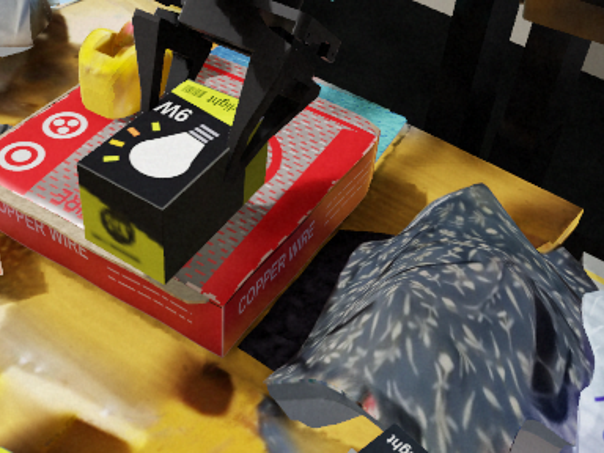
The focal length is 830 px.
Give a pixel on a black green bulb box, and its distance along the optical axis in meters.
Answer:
(169, 191), 0.429 meters

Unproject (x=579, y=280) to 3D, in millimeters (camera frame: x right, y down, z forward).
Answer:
(203, 40, 611)

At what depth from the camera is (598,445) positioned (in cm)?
47.0

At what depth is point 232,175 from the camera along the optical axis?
18.67 inches

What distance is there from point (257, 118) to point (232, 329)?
0.478ft

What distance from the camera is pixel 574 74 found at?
0.959 metres

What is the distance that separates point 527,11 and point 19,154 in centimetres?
35.2

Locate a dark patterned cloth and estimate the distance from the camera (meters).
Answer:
[456, 313], 0.479 meters

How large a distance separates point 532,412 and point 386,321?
0.097 meters

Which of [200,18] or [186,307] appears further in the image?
[186,307]

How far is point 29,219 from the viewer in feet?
1.847

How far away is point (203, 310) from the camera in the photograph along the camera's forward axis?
510mm

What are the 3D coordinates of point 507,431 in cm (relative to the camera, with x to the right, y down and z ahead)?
(11.2, 11.2, 45.4)

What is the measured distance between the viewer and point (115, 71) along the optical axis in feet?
1.930

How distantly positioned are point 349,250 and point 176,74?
7.45 inches

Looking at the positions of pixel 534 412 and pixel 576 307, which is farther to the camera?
pixel 576 307

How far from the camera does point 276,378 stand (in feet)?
1.640

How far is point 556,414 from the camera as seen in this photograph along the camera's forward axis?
1.574ft

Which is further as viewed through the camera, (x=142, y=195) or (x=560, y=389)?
(x=560, y=389)
